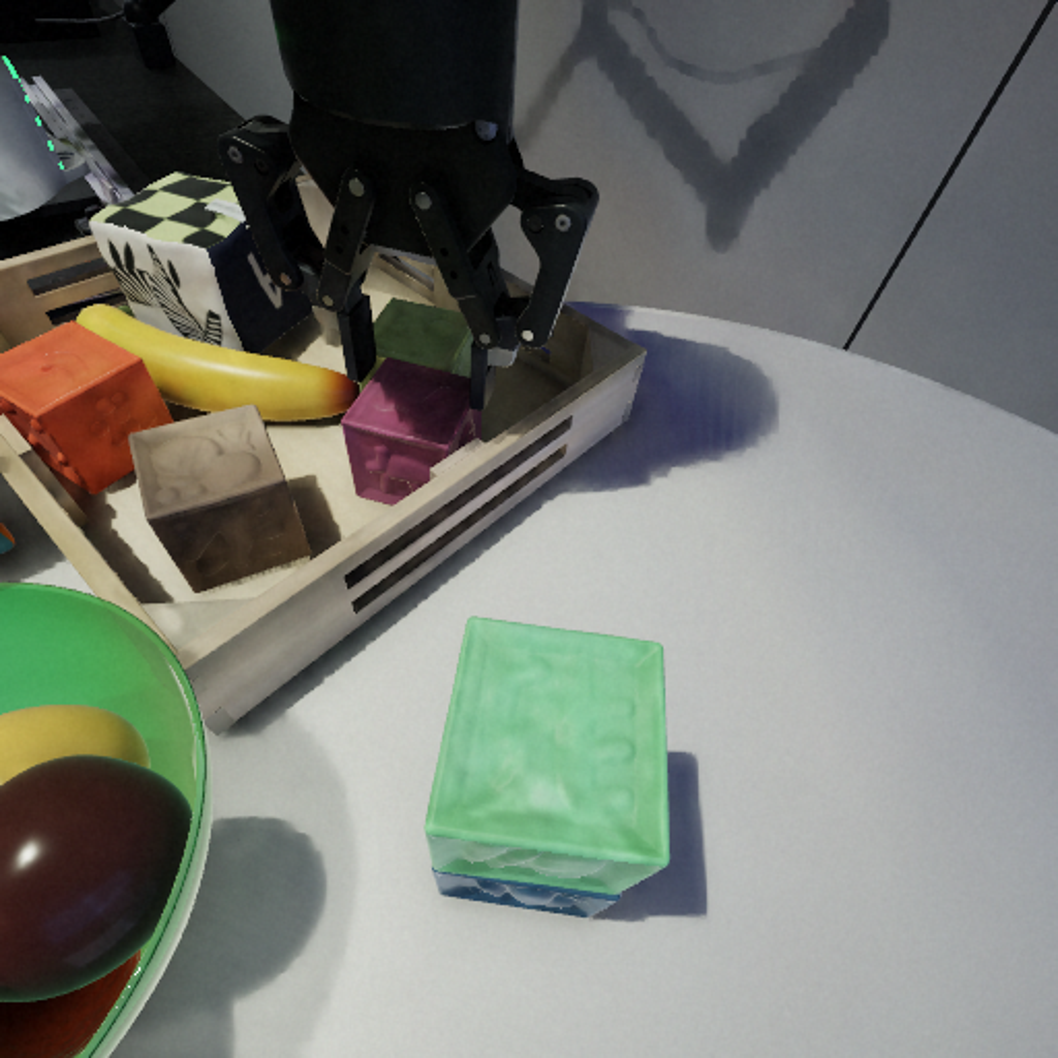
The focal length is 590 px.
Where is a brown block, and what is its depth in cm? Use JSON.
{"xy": [195, 480], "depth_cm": 24.8}
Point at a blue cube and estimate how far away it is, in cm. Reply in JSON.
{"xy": [565, 904], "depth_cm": 19.6}
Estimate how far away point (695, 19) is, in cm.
75.9
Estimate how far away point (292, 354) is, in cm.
38.4
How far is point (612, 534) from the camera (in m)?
0.32
